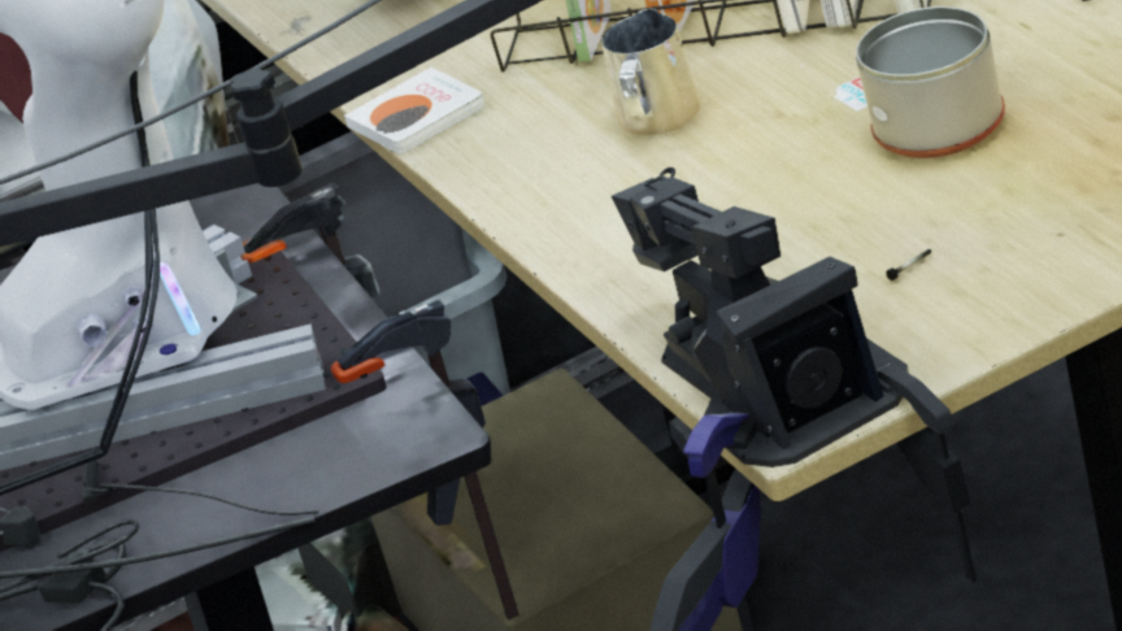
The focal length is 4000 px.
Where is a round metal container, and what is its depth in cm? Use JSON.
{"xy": [926, 86], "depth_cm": 335.6}
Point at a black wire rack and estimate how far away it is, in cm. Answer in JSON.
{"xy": [723, 5], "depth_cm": 370.7}
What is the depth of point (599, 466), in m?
4.115
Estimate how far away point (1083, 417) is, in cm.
336.9
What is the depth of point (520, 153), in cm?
356.1
